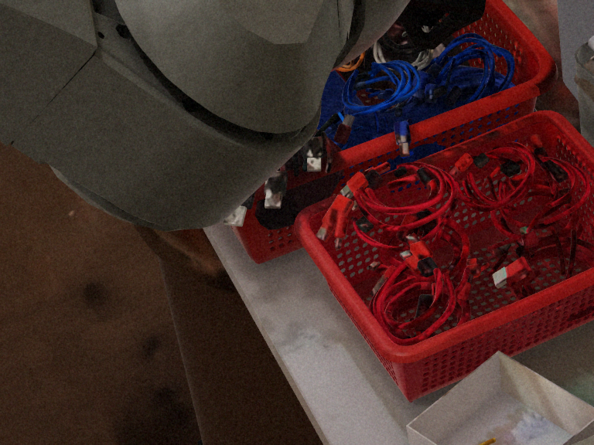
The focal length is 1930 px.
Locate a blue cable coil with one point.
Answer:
(396, 99)

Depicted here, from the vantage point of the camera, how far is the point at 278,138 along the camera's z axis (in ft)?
2.520

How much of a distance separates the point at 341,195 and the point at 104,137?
0.595 metres

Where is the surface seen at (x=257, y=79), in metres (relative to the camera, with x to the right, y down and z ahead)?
(-0.015, -0.055, 0.746)

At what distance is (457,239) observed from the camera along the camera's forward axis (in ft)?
4.593

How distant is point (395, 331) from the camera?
129.1 centimetres

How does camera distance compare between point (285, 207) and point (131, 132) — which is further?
point (285, 207)

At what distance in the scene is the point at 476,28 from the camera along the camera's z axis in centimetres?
148.3

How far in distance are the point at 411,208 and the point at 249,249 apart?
0.147 m

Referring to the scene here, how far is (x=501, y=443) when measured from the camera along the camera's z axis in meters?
1.269

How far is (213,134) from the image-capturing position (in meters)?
0.741

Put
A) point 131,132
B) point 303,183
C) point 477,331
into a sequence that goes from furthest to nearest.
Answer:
point 303,183, point 477,331, point 131,132

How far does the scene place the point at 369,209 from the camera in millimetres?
1413

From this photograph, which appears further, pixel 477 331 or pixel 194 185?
pixel 477 331

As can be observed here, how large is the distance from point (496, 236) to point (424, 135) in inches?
3.84

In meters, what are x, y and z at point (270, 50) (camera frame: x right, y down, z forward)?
(-0.010, -0.067, 0.747)

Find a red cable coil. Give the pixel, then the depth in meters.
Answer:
(425, 324), 1.260 meters

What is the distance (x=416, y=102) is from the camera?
4.689ft

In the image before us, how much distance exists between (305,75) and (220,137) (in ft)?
0.163
